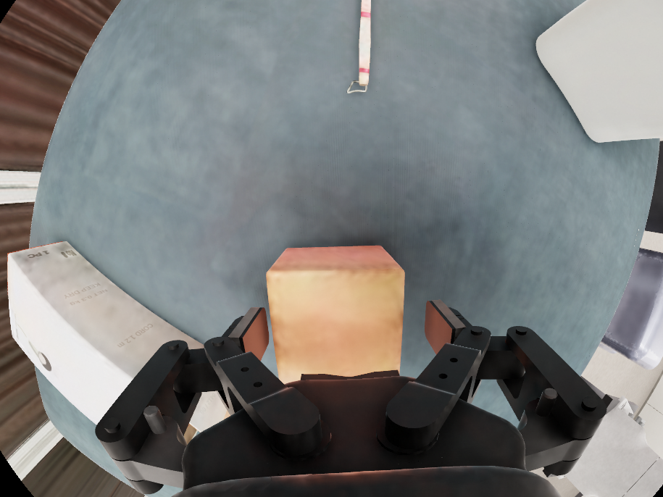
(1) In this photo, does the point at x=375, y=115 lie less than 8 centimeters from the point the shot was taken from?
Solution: no
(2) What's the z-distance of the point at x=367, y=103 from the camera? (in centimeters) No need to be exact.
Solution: About 18 centimeters from the camera.
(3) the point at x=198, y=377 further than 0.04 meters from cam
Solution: yes
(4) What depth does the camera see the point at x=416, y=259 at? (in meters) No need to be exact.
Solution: About 0.20 meters.
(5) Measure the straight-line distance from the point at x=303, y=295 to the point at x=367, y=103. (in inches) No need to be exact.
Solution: Estimated: 6 inches.
